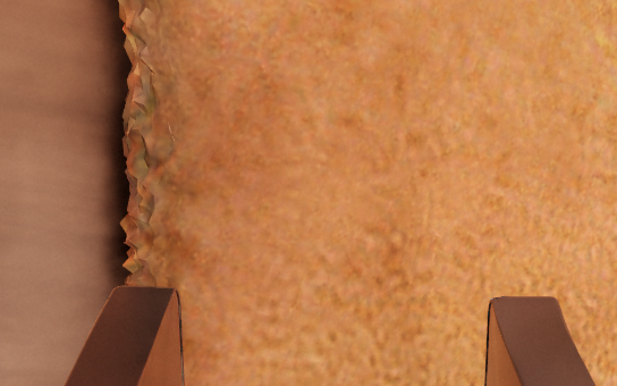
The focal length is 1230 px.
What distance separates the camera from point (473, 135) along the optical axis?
0.186 m

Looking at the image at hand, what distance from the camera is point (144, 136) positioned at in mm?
162

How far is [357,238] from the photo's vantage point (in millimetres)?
181

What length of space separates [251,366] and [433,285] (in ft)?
0.106

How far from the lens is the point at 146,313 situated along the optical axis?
125 millimetres

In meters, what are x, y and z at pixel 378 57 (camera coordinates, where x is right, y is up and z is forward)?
(0.010, 0.019, 0.174)

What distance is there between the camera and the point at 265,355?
179mm

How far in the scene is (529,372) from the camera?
0.113 meters

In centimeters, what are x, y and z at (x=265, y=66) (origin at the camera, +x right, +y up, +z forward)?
(-0.6, 1.7, 16.6)

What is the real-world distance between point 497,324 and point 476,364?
7.9 cm

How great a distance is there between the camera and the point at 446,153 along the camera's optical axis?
7.27 inches

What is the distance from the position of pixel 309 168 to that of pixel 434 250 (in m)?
0.028

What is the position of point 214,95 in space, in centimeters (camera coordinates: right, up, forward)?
(-1.2, 1.3, 16.4)

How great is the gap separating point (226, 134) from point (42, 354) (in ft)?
0.131

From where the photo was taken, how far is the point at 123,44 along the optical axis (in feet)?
0.540

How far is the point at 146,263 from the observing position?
0.549 ft

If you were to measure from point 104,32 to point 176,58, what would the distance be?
0.011 m
